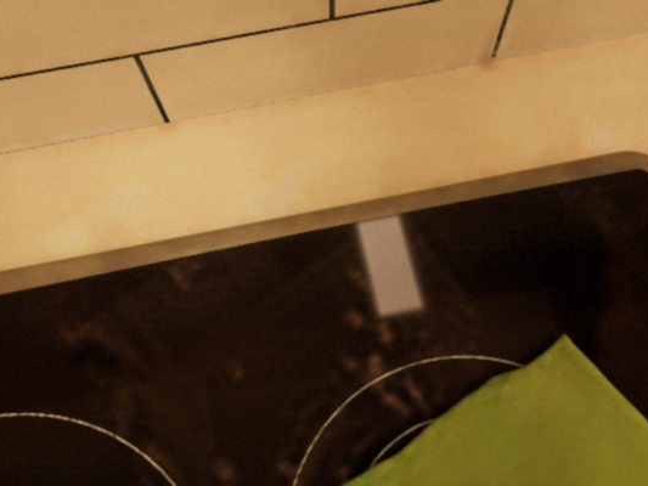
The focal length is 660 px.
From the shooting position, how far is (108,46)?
15.7cm

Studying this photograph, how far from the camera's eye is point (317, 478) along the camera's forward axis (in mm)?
159

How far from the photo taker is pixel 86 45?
0.155 meters

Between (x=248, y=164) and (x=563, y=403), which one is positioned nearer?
(x=563, y=403)

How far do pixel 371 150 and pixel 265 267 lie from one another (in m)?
0.048

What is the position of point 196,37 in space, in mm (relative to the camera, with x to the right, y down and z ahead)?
(-32, -51, 161)

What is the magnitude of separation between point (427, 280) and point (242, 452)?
0.065 m

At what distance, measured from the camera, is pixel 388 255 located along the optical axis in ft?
0.582

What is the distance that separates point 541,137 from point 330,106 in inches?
2.47

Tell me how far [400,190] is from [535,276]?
44 mm

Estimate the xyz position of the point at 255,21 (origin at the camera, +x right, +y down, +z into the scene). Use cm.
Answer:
(-1.7, -5.4, 16.0)

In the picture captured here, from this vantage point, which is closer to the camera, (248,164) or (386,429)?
(386,429)

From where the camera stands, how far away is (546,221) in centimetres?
18.1

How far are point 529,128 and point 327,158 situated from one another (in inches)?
2.37

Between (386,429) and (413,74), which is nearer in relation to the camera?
(386,429)

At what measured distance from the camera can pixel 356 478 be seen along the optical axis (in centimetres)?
15.7

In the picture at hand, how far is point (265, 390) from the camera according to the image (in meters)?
0.166

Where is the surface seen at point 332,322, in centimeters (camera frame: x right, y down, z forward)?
(0.2, 2.1, 17.1)

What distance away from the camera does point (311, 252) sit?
17.8 centimetres

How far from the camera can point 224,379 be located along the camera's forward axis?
166 mm

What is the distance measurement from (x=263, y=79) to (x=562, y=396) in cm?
11.5
